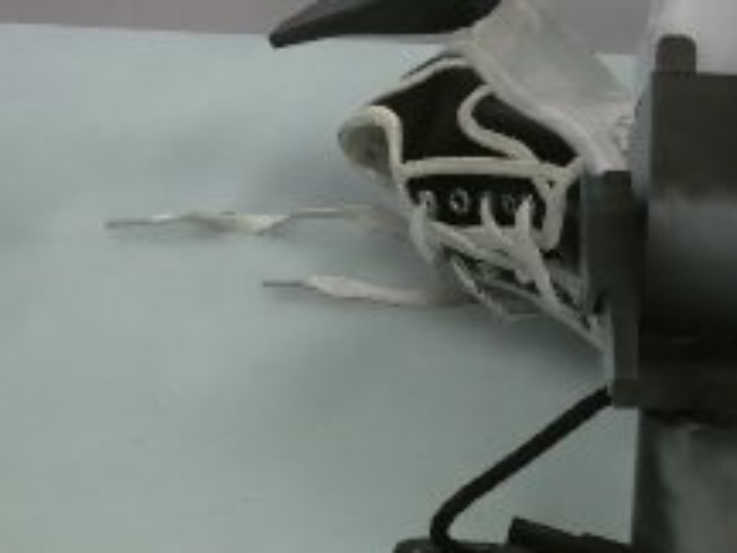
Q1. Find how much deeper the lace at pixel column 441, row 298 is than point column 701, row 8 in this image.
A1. around 0.38m

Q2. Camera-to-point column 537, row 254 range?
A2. around 1.55m

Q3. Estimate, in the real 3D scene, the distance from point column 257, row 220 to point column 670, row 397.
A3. around 0.51m

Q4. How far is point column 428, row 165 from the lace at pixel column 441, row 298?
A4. around 0.07m

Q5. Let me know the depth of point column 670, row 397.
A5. around 1.25m

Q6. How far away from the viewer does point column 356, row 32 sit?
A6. around 1.70m

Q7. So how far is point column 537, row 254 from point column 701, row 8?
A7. around 0.30m

